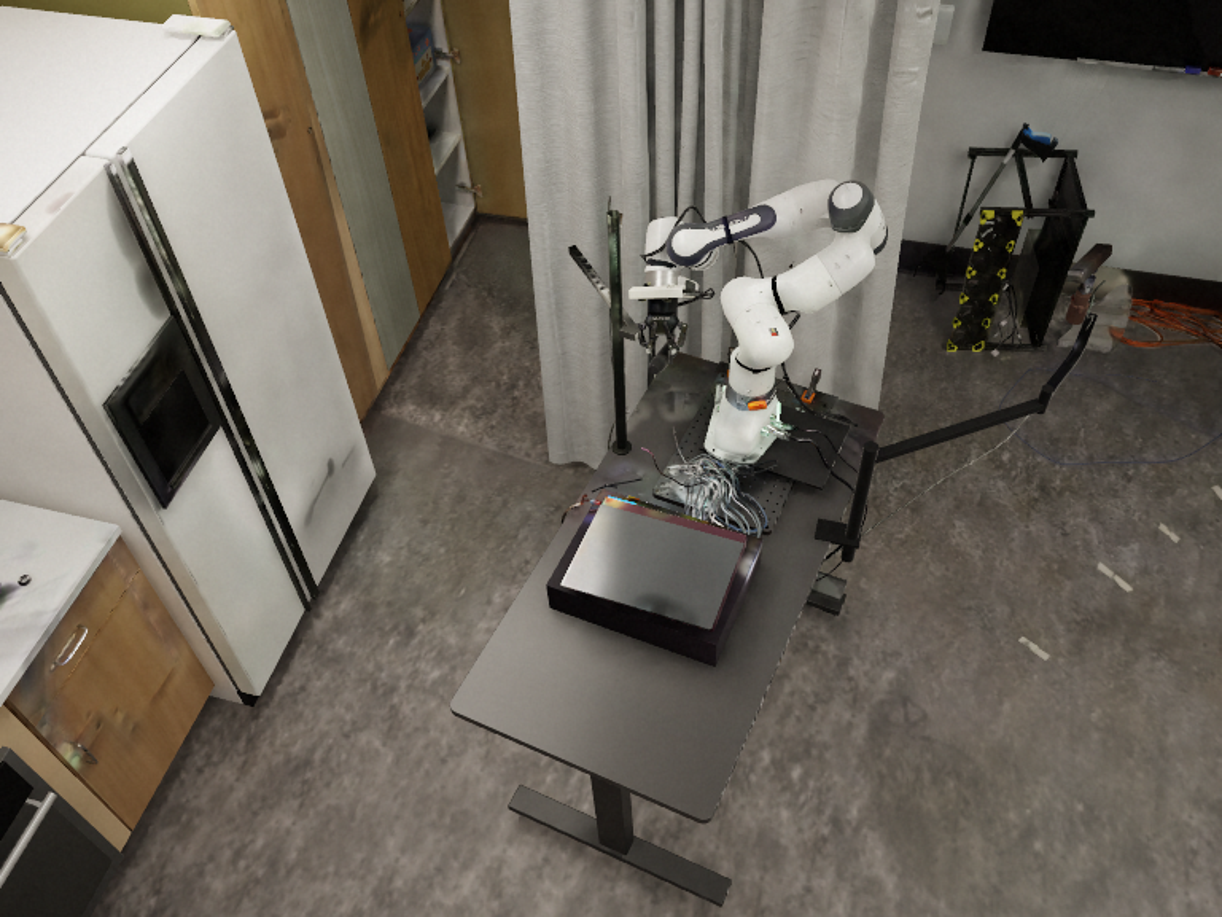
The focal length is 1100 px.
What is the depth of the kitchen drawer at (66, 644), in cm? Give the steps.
True size ≈ 44.8 cm
Endpoints: (19, 714), (131, 552)
Apparent size = √((131 − 19)² + (714 − 552)²) = 197 px
Depth = focal length × true size ÷ apparent size = 1100 × 44.8 ÷ 197 = 250.2 cm
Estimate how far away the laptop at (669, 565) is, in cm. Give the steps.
True size ≈ 34.7 cm
Endpoints: (582, 539), (731, 584)
Apparent size = √((731 − 582)² + (584 − 539)²) = 156 px
Depth = focal length × true size ÷ apparent size = 1100 × 34.7 ÷ 156 = 244.7 cm
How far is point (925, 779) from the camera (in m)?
3.040
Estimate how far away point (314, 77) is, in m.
3.126
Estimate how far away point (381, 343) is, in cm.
387.4
